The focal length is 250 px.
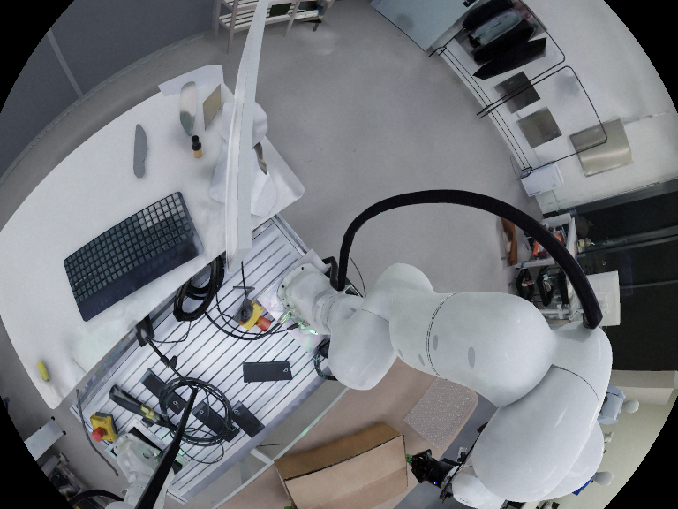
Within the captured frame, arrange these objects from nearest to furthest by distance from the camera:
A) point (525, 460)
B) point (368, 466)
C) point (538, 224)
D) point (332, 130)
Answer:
1. point (525, 460)
2. point (538, 224)
3. point (368, 466)
4. point (332, 130)

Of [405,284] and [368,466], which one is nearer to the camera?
[405,284]

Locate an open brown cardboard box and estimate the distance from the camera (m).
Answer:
(360, 485), 0.493 m

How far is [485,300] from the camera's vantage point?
221 millimetres

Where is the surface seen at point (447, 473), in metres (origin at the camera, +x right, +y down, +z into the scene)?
(0.279, 0.563, 0.437)

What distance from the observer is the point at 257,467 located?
3.995 feet

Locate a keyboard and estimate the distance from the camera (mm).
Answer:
(161, 231), 540 mm

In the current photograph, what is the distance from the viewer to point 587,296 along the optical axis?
0.546 ft

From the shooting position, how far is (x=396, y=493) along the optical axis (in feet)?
1.732

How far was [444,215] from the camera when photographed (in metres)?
2.111

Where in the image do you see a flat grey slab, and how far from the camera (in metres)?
(139,154), 0.528 metres

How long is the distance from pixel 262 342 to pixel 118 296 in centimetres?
43.9

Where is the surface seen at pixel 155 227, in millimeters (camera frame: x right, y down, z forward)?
(-473, -69, 532)

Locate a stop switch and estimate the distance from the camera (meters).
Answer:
(105, 420), 0.405 meters

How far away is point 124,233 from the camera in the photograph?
49.5cm

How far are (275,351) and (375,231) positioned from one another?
1.258 m

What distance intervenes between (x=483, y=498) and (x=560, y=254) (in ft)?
1.694

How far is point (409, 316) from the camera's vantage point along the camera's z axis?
0.303 metres

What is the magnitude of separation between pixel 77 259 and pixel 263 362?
0.633 m

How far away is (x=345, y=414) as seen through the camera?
0.627m

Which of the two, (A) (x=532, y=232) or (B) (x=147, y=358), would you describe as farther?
(B) (x=147, y=358)
